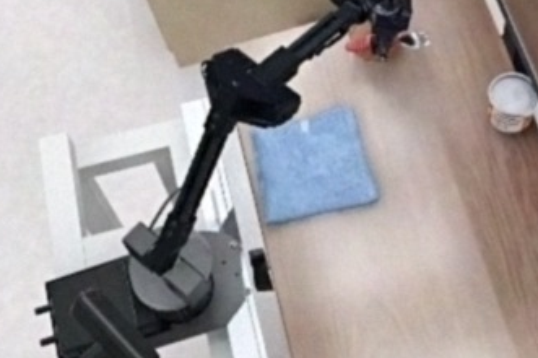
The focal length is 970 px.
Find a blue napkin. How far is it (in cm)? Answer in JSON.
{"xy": [306, 170], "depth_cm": 129.9}
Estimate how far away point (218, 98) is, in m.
1.015
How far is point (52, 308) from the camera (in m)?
1.178
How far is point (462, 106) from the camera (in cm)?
135.7
